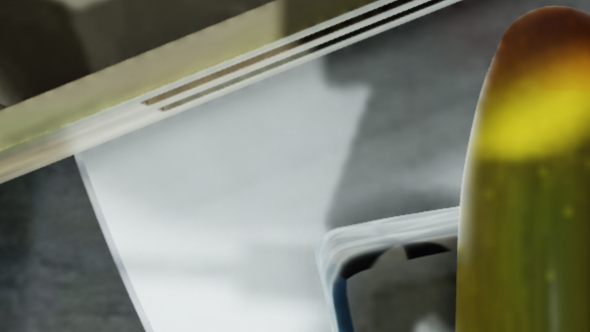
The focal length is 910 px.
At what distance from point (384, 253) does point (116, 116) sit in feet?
0.267

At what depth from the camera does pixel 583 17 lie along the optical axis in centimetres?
16.4

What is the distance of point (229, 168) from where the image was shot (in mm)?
262

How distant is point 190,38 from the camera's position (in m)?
0.209

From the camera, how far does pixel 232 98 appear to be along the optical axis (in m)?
0.263

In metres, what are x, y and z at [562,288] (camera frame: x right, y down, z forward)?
(0.043, 0.020, 0.145)

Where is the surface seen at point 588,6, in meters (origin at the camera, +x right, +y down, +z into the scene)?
(0.083, -0.045, 0.259)

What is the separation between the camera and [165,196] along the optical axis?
0.863 feet

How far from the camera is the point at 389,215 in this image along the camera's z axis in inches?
10.24

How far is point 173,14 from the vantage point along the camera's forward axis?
259mm

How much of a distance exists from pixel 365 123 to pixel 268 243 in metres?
0.044

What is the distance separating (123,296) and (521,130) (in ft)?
2.907

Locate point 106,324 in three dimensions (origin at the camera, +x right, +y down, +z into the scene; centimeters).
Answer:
(-20.7, 17.4, 99.9)

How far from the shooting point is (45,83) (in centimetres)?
26.0

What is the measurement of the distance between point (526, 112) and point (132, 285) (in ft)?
0.472

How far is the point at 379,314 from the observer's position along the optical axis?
6.90 inches

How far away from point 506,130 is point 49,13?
0.498ft
